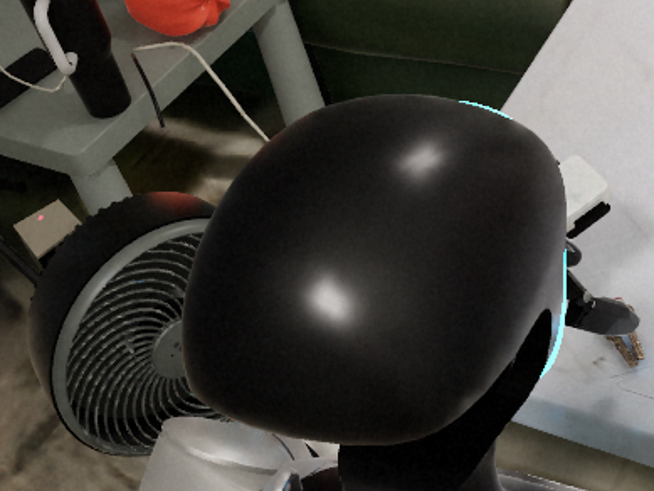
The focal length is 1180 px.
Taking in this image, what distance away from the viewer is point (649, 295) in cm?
99.3

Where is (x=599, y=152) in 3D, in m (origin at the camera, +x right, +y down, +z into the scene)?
(0.260, -0.089, 1.126)

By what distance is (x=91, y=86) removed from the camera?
1794mm

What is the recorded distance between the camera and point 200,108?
2.602 m

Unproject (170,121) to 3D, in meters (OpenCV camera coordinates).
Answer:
(-0.337, -0.266, 2.592)

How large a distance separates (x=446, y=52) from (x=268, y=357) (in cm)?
180.6

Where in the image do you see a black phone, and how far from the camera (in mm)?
(4, 91), 1937 mm

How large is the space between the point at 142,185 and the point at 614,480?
1.191 metres

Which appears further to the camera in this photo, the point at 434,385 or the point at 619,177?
the point at 619,177

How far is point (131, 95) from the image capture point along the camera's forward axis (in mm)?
1868

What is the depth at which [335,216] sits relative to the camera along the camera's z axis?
0.342 m

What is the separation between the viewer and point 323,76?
236.1 centimetres

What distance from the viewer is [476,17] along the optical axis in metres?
1.998

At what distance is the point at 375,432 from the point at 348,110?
0.108 meters

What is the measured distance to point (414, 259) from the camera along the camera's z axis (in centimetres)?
33.7

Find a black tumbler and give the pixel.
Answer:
(68,0)

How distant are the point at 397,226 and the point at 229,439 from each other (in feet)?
0.820
